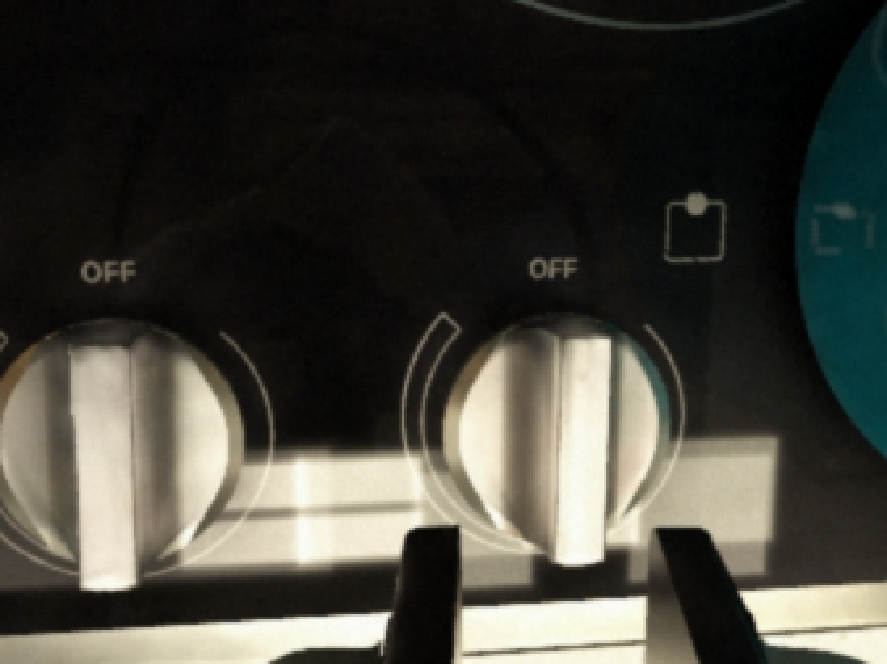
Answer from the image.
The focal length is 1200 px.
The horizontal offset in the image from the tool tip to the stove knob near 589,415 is 0.008 m to the right.
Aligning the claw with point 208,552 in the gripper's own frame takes 0.057 m to the left and 0.019 m down.
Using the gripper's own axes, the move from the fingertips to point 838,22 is 0.053 m to the right, 0.069 m up and 0.089 m forward.
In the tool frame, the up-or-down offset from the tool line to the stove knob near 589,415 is 0.007 m up.
